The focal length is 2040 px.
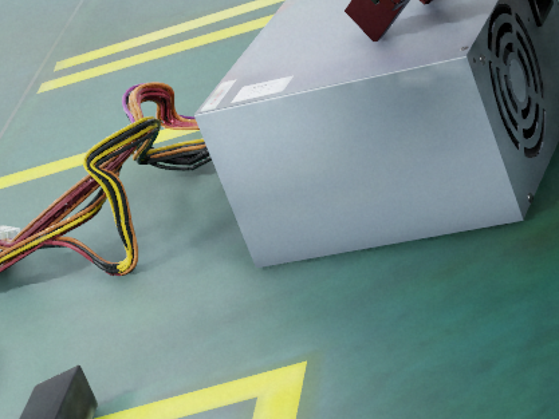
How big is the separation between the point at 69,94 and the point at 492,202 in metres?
0.510

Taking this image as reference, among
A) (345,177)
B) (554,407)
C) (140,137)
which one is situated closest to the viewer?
(554,407)

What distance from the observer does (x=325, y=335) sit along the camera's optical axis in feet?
3.010

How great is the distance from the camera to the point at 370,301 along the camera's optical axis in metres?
0.932

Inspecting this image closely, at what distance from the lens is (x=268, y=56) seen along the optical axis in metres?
1.019

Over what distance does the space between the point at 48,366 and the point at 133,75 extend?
1.373 ft

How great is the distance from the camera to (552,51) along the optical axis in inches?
40.77

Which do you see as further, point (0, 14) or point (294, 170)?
point (0, 14)

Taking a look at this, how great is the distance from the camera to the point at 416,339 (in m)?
0.882

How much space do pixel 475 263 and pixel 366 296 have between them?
52 mm

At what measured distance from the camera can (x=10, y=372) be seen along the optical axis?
1005mm

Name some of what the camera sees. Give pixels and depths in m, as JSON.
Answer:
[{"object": "grey power supply", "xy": [367, 161], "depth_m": 0.961}]

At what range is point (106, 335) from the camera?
100.4 centimetres

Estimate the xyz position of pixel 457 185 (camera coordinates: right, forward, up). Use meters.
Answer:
(0.083, 0.952, 0.011)

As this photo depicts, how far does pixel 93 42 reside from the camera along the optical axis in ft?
4.886

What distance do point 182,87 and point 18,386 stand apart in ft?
1.226

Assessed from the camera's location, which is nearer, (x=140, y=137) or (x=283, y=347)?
(x=283, y=347)

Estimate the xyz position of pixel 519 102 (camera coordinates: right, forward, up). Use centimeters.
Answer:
(11.4, 97.5, 5.1)
